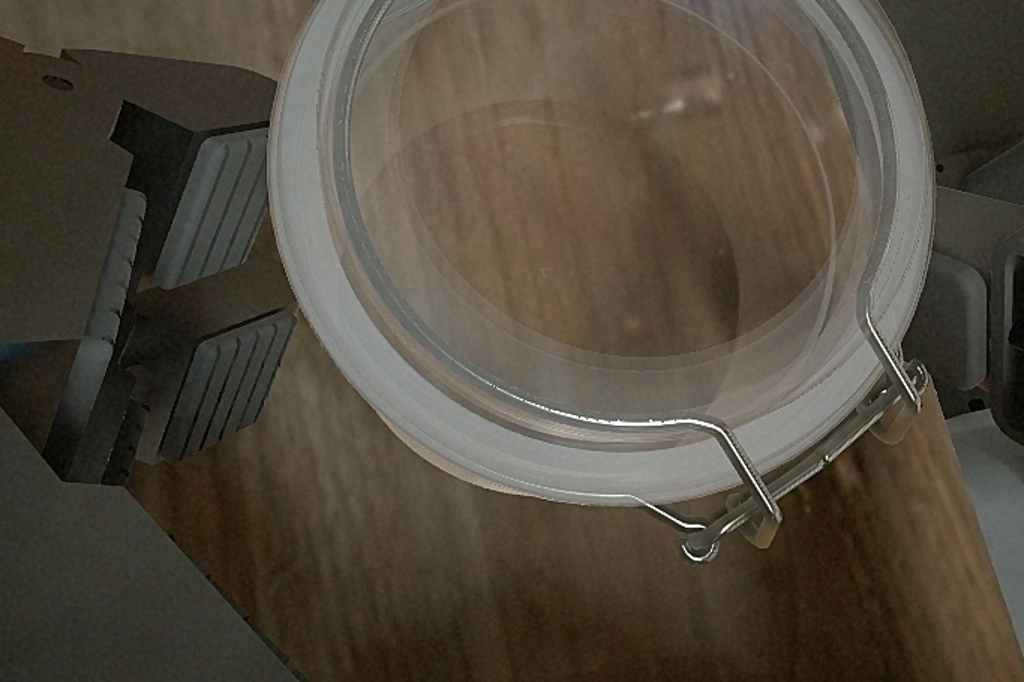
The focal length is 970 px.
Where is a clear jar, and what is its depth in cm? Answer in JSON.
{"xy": [675, 267], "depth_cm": 10.2}
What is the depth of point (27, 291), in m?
0.072
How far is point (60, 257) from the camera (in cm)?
7.7
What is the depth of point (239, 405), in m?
0.142
